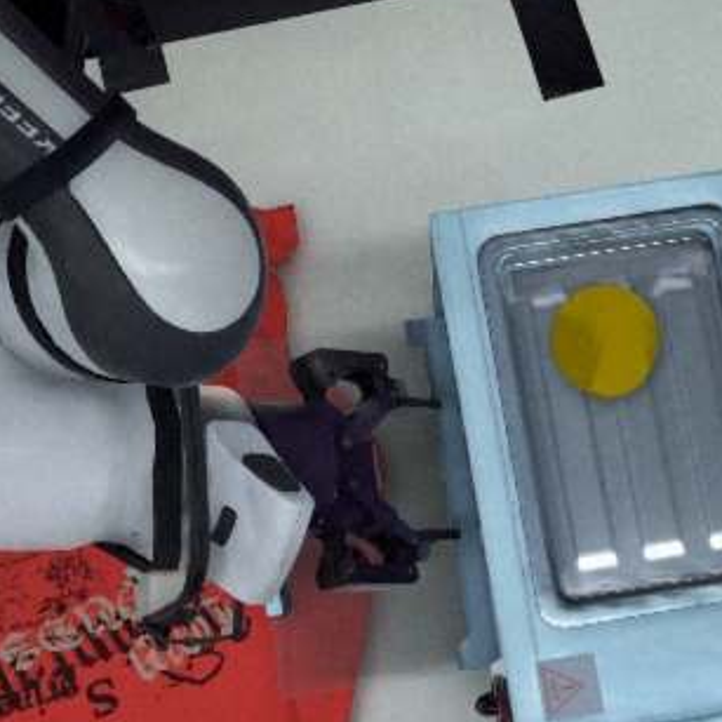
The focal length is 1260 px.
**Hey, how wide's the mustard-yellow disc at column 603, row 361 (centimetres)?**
~6 cm.

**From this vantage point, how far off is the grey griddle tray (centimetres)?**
~72 cm.

